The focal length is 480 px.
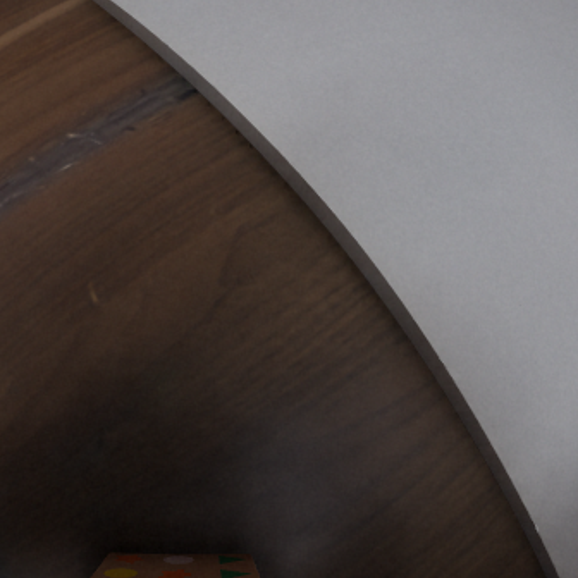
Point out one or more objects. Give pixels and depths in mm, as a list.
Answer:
- white rectangular sheet (537,112): 232 mm

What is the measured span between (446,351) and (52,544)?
0.554ft

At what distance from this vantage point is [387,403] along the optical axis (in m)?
0.182

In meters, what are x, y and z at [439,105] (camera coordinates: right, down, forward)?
(0.075, -0.091, 0.217)

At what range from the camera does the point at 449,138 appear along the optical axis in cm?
21.1

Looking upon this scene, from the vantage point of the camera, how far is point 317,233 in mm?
197

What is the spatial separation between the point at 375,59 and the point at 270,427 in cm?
18.0

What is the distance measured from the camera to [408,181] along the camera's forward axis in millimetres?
198

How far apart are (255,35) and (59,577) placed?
0.252 meters

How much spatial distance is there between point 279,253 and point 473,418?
0.332 feet

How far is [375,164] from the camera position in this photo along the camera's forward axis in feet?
0.645

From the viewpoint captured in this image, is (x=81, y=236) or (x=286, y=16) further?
(x=286, y=16)

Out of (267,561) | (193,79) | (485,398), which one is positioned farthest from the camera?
(193,79)

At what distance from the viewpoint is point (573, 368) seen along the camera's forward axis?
19.0 cm

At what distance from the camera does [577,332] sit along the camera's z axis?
19.6 centimetres

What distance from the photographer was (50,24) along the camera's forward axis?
21.3 centimetres

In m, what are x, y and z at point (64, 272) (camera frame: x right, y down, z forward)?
(-0.088, -0.009, 0.174)

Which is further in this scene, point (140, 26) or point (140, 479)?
point (140, 26)
